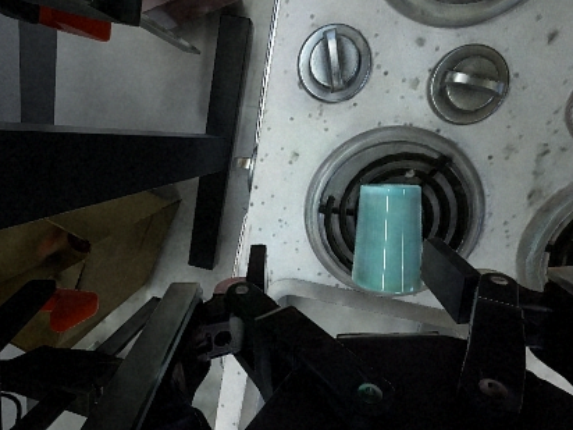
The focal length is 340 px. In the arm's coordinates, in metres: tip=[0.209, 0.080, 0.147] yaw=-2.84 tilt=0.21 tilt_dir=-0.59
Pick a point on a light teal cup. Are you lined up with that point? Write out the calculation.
Light teal cup: at (388, 266)
Where the gripper would land: (334, 211)
Gap right in the picture ≈ 0.031 m
Gap up in the picture ≈ -0.025 m
Picture right, in the arm's axes = (cos(yaw), sin(yaw)) = (cos(-2.84), sin(-2.84)) = (-0.955, -0.297)
Picture up, in the arm's axes = (-sin(yaw), cos(yaw)) = (0.297, -0.955)
Move = gap right × picture right + gap up × picture up = 0.031 × (-0.955, -0.297) + (-0.025) × (0.297, -0.955) = (-0.037, 0.015) m
Target = tip + move = (0.209, 0.080) + (-0.037, 0.015) = (0.172, 0.095) m
Distance to move = √((-0.037)² + 0.015²) = 0.040 m
Lined up (within 0.02 m)? 0.040 ≥ 0.02, so no
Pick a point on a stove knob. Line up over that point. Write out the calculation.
Stove knob: at (470, 73)
Where the gripper would land: (334, 211)
Gap right in the picture ≈ 0.091 m
Gap up in the picture ≈ 0.093 m
Picture right, in the arm's axes = (cos(yaw), sin(yaw)) = (cos(-2.84), sin(-2.84)) = (-0.955, -0.297)
Picture up, in the arm's axes = (-sin(yaw), cos(yaw)) = (0.297, -0.955)
Move = gap right × picture right + gap up × picture up = 0.091 × (-0.955, -0.297) + 0.093 × (0.297, -0.955) = (-0.059, -0.116) m
Target = tip + move = (0.209, 0.080) + (-0.059, -0.116) = (0.150, -0.036) m
Distance to move = √((-0.059)² + (-0.116)²) = 0.130 m
Already lined up (within 0.02 m)? 0.130 ≥ 0.02, so no
